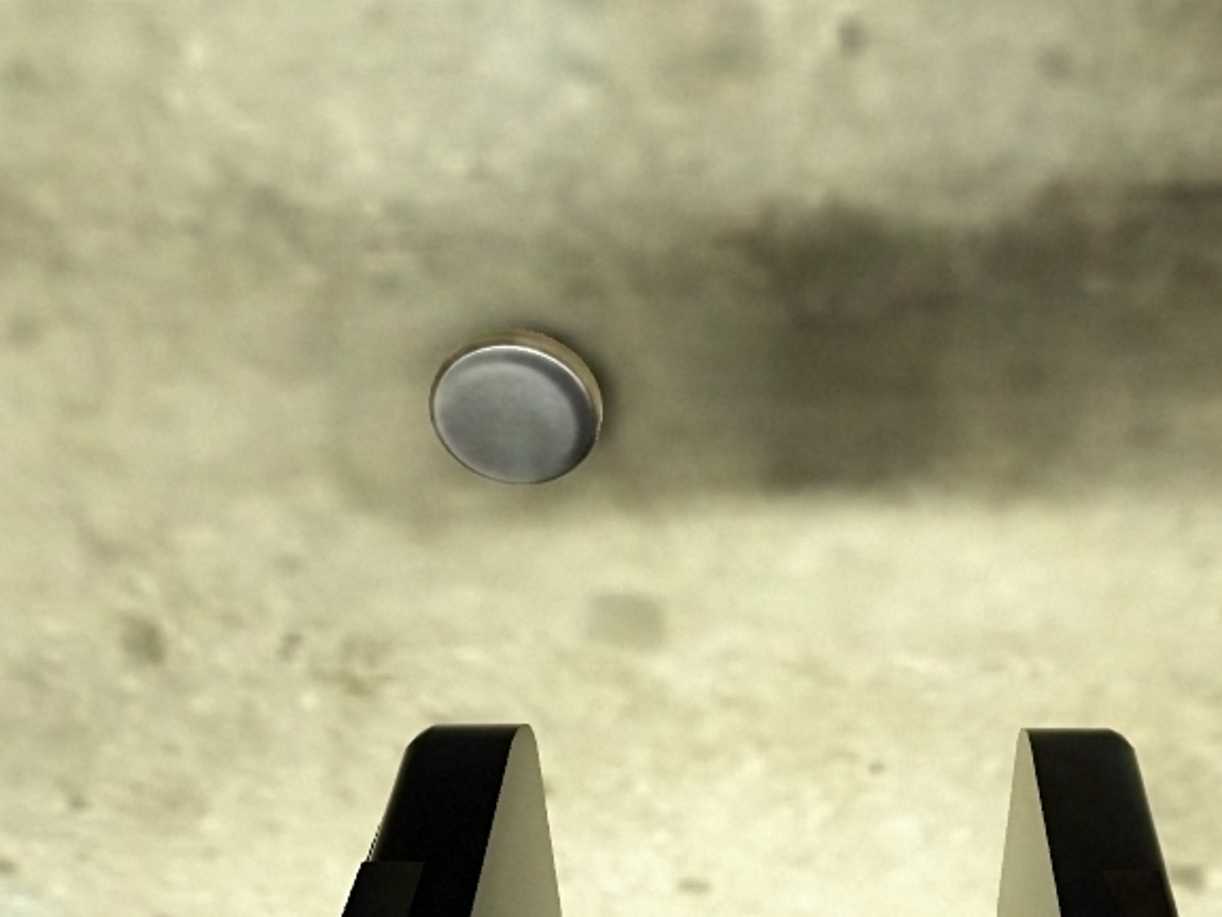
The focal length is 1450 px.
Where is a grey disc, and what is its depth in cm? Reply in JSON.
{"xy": [531, 417], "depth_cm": 13.1}
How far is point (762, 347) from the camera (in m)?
0.131
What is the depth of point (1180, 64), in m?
0.118
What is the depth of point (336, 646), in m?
0.149
